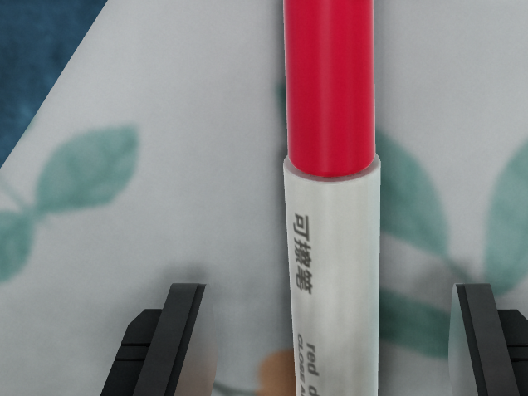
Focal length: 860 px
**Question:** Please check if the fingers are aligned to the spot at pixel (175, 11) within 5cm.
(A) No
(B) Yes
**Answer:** A

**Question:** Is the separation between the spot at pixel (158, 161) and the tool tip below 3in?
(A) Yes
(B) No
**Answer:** A

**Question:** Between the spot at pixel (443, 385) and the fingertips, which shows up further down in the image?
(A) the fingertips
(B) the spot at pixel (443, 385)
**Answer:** B

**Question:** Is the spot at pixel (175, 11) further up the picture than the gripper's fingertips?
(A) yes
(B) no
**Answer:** A

